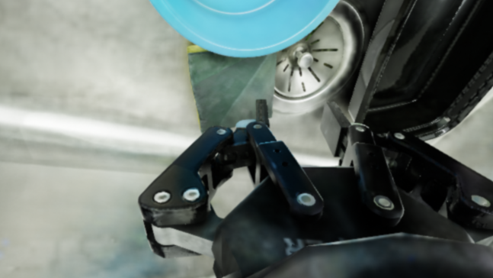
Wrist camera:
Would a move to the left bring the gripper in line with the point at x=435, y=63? no
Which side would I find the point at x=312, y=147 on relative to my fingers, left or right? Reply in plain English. To bring the tool in line with the point at x=312, y=147, nudge it right.
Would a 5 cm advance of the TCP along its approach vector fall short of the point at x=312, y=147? yes
